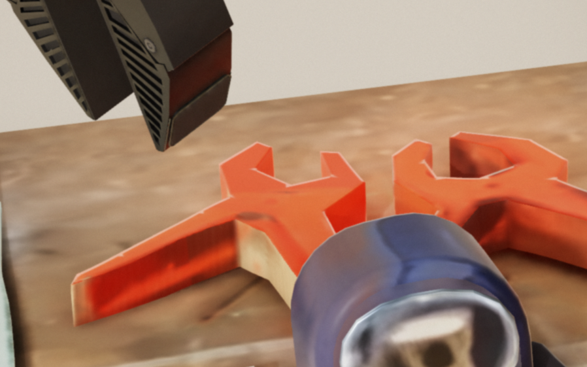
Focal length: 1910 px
1. Estimate the camera's range to the orange clamp at (260, 231). Answer in centimetres. A rough figure will do. Reply in plain English.
The distance from the camera to the orange clamp at (260, 231) is 64 centimeters.
2. I'd like the distance from the camera to the spot at (372, 89). Answer in centimetres. A rough figure will do. Reply in plain English.
The spot at (372, 89) has a depth from the camera of 79 centimeters.
3. Ranking the spot at (335, 303) and the spot at (142, 338) by distance from the camera, which comes out farther? Reply in plain English.
Out of the spot at (335, 303) and the spot at (142, 338), the one further from the camera is the spot at (142, 338).
4. How far into the scene is the spot at (306, 156), counting from the camera, in centimetres? A rough figure will do. Reply in plain English.
The camera sees the spot at (306, 156) at a depth of 74 centimeters.
5. Check the photo: how much farther is the spot at (232, 190) than the spot at (397, 282), in centimetres? A rough figure will do. Reply in plain English.
With the spot at (397, 282) set to zero depth, the spot at (232, 190) sits at 13 centimeters.
6. So how far away from us is the spot at (107, 249) in this picture, in centimetres? A rough figure will do. Reply in plain English.
As far as I can tell, the spot at (107, 249) is 68 centimeters from the camera.
